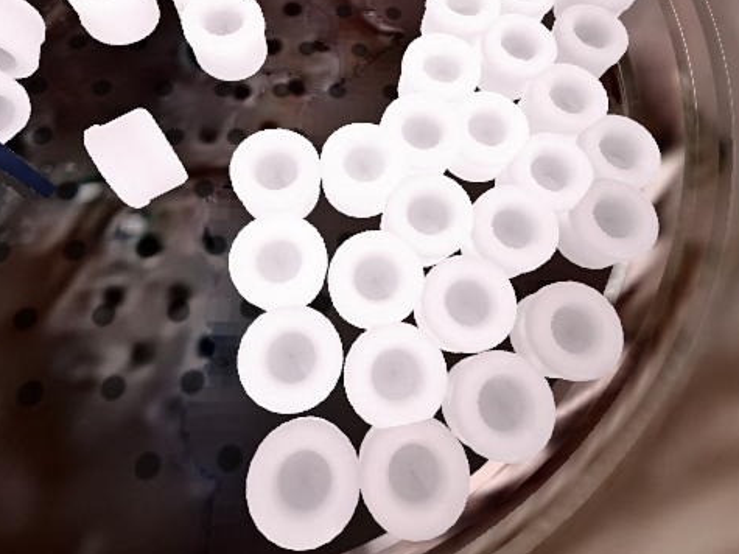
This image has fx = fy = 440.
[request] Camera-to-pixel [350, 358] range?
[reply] 0.104 meters
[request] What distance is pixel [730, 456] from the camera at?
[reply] 0.076 meters
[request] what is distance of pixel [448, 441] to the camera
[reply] 0.102 meters
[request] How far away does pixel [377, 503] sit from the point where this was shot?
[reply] 0.098 meters
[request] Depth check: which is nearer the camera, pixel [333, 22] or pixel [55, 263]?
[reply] pixel [55, 263]
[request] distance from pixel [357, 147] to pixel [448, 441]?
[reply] 0.076 meters
